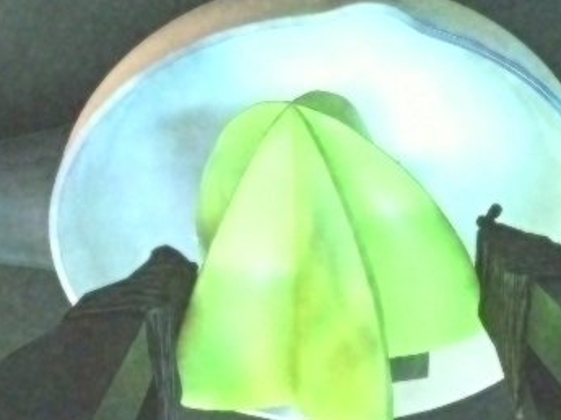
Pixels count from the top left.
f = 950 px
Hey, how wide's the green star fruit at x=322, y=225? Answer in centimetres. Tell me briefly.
Around 4.6 cm across.
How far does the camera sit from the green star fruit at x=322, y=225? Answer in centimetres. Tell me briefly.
11.9 cm from the camera.
